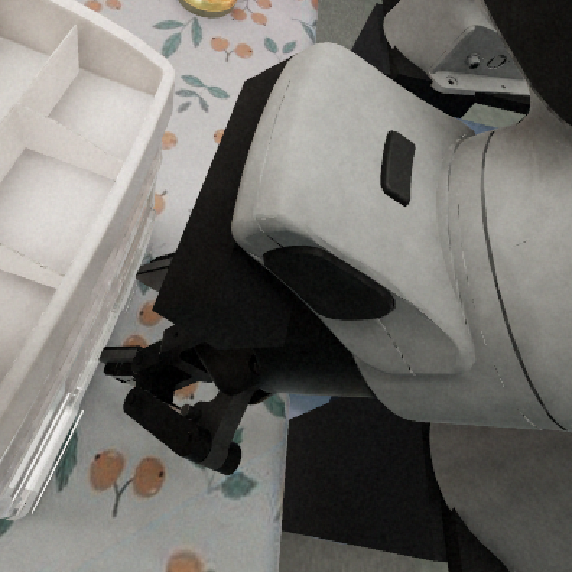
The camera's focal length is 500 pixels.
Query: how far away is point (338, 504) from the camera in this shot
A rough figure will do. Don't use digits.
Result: Sixty-one centimetres.
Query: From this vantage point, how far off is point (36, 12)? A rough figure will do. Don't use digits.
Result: Twenty-two centimetres.
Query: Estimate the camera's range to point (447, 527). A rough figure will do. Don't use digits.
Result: Forty-three centimetres.
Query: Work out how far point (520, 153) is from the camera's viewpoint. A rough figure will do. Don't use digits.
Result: Twelve centimetres.
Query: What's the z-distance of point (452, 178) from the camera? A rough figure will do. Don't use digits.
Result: Thirteen centimetres.
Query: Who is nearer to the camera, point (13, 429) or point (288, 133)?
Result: Point (288, 133).
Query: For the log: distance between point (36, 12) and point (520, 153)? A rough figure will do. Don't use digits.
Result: Twenty-three centimetres.
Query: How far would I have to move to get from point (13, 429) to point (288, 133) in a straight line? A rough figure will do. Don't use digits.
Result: Sixteen centimetres.
